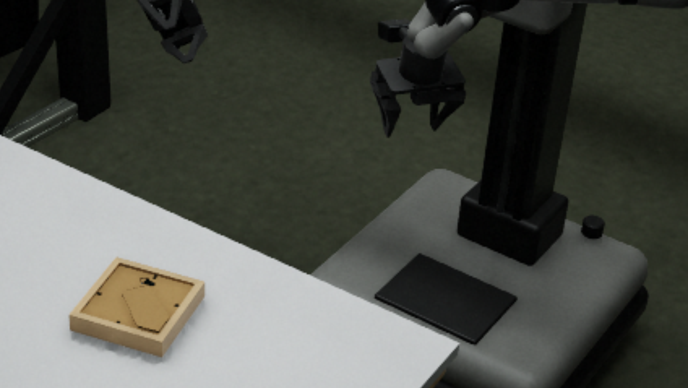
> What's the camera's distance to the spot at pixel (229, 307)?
1.67 m
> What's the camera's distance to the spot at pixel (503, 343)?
2.25 m
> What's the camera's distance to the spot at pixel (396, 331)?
1.65 m
